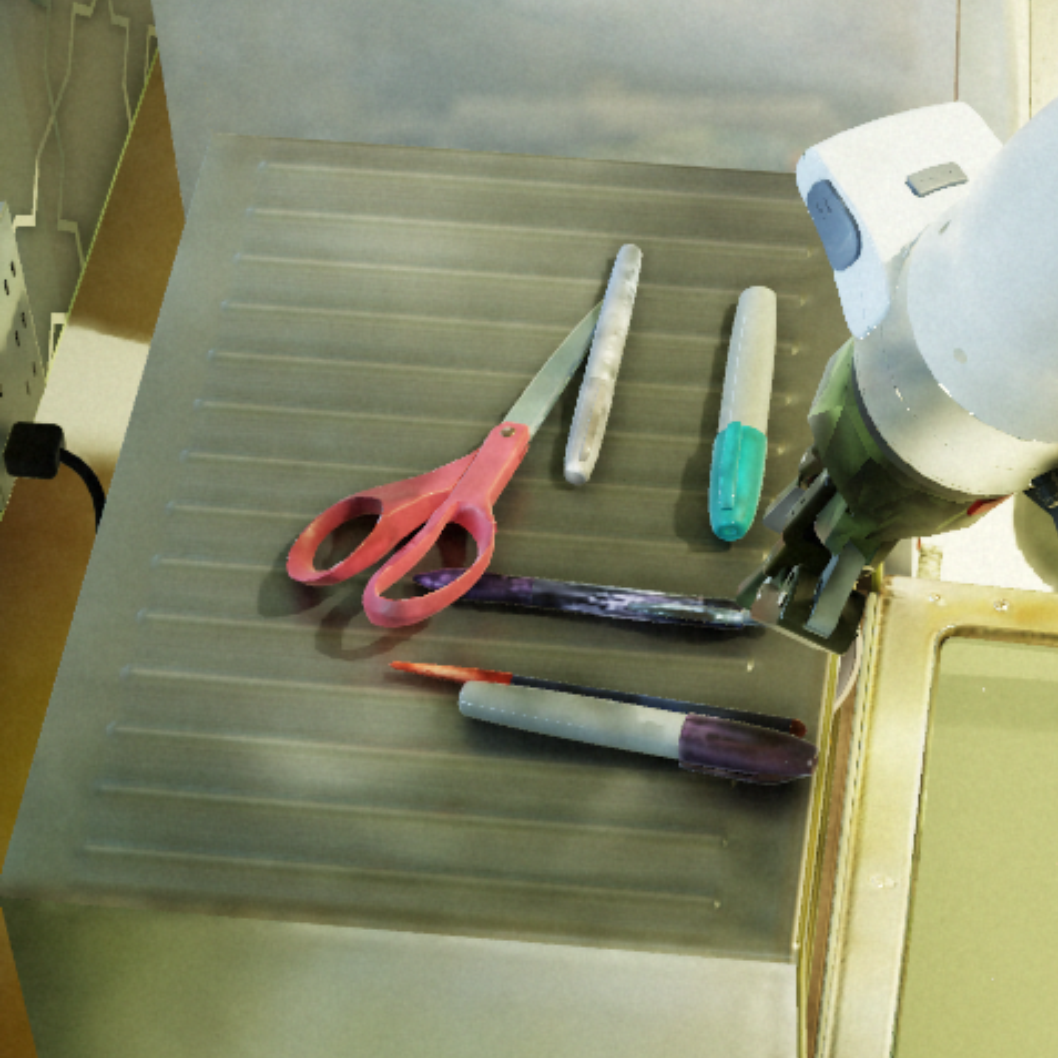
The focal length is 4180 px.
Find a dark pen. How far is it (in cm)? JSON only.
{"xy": [593, 597], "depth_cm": 161.5}
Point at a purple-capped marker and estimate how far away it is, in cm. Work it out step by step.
Location: (624, 717)
Edge pixels: (459, 696), (678, 736)
Span in pixels = sqrt((678 - 459)**2 + (736 - 696)**2) = 223 px
Real span ~ 8.6 cm
Depth = focal length * real span / span in pixels = 4180 * 8.6 / 223 = 161.2 cm
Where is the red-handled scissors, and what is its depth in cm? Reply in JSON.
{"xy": [469, 477], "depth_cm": 165.1}
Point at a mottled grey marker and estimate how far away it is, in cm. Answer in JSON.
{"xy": [606, 347], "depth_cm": 170.4}
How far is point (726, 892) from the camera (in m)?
1.532
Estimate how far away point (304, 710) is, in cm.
159.4
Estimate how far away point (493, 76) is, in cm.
189.5
